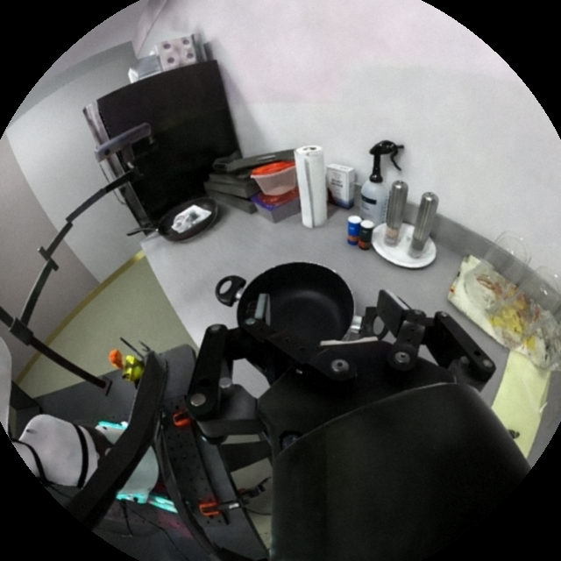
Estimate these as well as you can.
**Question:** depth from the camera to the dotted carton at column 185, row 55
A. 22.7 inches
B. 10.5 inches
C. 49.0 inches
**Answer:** A. 22.7 inches

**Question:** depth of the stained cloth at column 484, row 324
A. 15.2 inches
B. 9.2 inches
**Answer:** A. 15.2 inches

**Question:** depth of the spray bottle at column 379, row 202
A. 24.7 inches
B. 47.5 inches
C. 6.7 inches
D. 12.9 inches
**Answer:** A. 24.7 inches

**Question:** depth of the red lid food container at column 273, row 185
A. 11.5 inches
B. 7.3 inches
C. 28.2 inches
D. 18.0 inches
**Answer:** C. 28.2 inches

